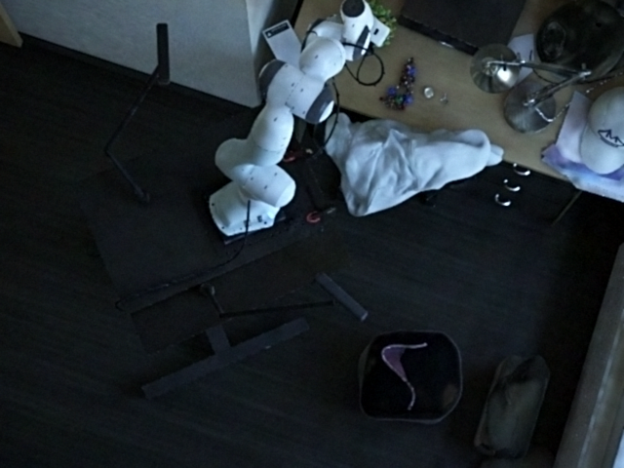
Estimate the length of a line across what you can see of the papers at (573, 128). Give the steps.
Physical span ≈ 22.0 cm
Edges: (569, 158), (579, 92)
Apparent span = √((579 − 569)² + (158 − 92)²) = 67 px
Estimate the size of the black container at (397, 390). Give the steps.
Physical span ≈ 37.2 cm
Edges: (357, 374), (461, 378)
Apparent span = √((461 − 357)² + (378 − 374)²) = 104 px
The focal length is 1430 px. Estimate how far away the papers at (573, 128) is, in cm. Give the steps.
Distance = focal length × physical span / apparent span = 1430 × 22.0 / 67 = 469.6 cm
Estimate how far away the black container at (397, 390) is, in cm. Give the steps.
Distance = focal length × physical span / apparent span = 1430 × 37.2 / 104 = 511.5 cm
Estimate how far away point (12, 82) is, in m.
5.342
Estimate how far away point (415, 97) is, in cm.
454.2
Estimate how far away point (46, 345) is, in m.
5.145
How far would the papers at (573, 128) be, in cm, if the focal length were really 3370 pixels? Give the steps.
Distance = focal length × physical span / apparent span = 3370 × 22.0 / 67 = 1106.6 cm
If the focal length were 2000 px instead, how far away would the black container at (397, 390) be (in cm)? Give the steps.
Distance = focal length × physical span / apparent span = 2000 × 37.2 / 104 = 715.4 cm
